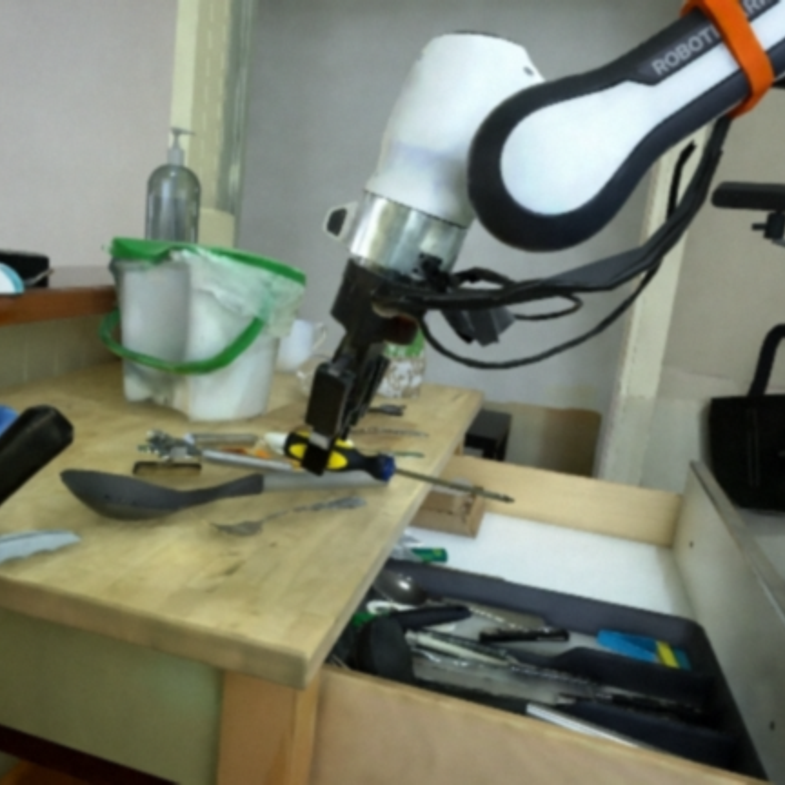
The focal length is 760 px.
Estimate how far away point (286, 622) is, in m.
0.527
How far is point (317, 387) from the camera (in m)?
0.583
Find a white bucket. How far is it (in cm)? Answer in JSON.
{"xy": [209, 320], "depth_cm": 98.9}
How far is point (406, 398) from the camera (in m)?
1.328
